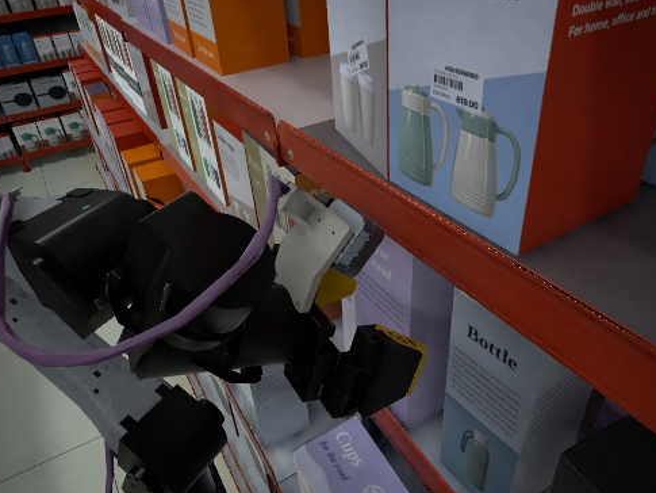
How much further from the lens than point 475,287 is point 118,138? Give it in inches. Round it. 53
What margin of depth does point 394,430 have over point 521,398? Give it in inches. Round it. 8
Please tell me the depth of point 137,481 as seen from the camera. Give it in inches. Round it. 16
